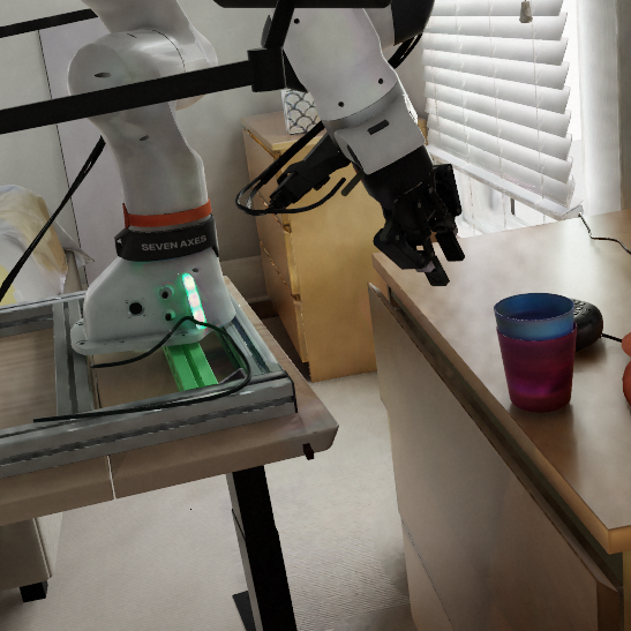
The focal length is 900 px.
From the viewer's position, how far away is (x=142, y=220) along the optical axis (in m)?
1.13

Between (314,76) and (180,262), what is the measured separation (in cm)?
38.2

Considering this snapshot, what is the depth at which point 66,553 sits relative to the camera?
2162 mm

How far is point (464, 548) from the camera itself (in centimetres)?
118.4

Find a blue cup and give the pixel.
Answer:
(536, 325)

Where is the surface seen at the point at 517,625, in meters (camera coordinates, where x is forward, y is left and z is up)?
(0.979, -0.212, -0.327)

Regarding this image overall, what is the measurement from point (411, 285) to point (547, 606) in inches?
21.26

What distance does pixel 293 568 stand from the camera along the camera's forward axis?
2008 mm

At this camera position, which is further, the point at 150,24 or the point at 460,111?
the point at 460,111

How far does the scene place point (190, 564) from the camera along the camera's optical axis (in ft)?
6.77

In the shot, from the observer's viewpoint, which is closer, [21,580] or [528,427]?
[528,427]

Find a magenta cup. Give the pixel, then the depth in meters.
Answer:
[540, 381], 0.882 meters

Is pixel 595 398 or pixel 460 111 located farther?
pixel 460 111

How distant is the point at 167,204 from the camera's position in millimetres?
1123

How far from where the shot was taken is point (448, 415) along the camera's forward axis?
3.632ft

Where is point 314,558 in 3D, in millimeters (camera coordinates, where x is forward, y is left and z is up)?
(2031, 4, -539)

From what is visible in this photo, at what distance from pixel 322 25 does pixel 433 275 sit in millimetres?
302

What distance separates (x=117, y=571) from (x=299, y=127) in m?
1.43

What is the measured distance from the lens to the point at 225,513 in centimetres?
224.5
